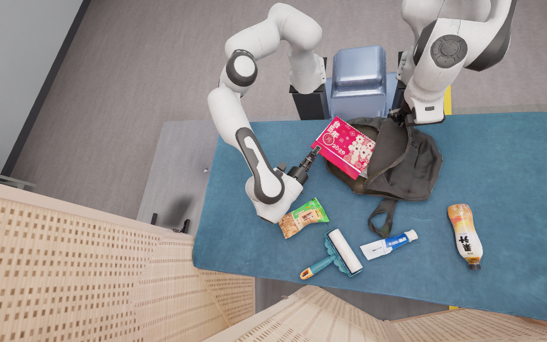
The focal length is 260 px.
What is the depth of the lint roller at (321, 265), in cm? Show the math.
Real size ≈ 21.7 cm
Opposite edges: (301, 278), (350, 247)
Apparent size = √((350 − 301)² + (278 − 247)²) = 58 px
Distance = focal length × real size / apparent size = 260 × 21.7 / 58 = 97.3 cm
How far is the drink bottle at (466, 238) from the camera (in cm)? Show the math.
Real size ≈ 19.3 cm
Opposite edges: (456, 204), (474, 263)
Apparent size = √((474 − 456)² + (263 − 204)²) = 62 px
Distance = focal length × real size / apparent size = 260 × 19.3 / 62 = 80.9 cm
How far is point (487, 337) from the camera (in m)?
0.91
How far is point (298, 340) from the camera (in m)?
0.59
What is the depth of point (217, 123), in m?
0.86
